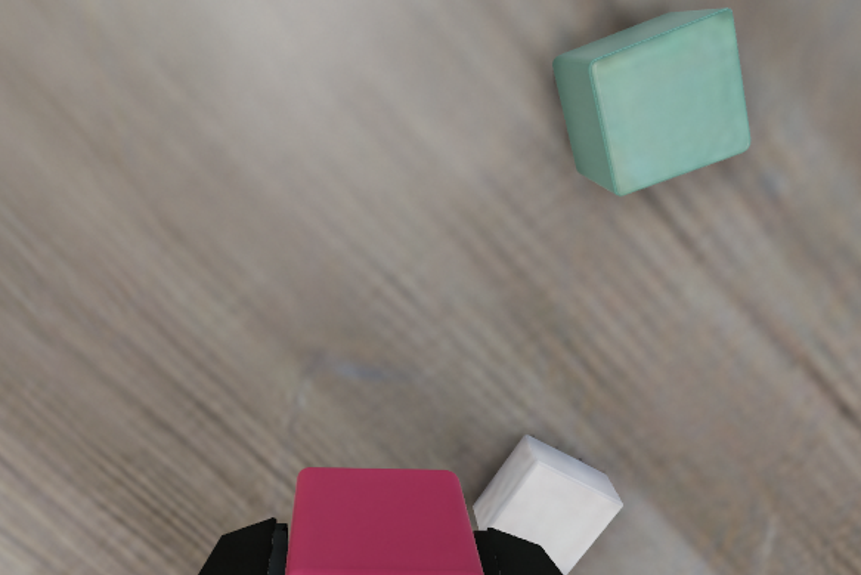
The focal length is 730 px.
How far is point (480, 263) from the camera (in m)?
0.20
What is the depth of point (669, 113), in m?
0.15
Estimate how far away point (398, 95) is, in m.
0.18
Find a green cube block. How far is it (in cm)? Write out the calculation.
Position in the image: (647, 113)
Endpoints: (567, 132), (741, 70)
Size in the image = sqrt((741 - 567)^2 + (132 - 70)^2) = 185 px
Physical size: about 3.9 cm
Depth = focal length * physical size / size in the image = 730 * 3.9 / 185 = 15.4 cm
